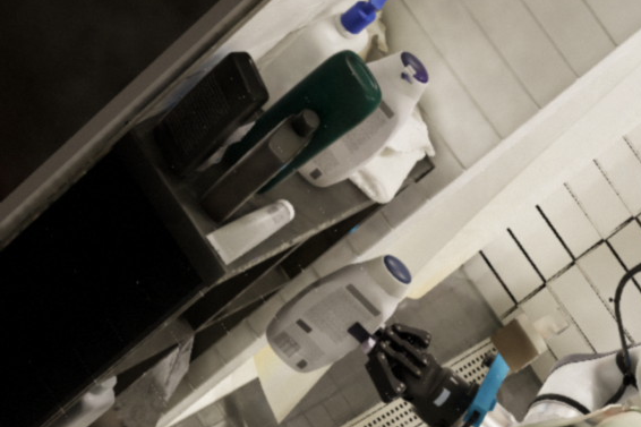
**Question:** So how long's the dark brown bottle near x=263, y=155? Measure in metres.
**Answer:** 0.15 metres.

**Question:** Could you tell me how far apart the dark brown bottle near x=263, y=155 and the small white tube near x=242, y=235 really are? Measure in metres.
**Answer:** 0.12 metres.

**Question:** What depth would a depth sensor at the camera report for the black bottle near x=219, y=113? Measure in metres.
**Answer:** 4.00 metres.

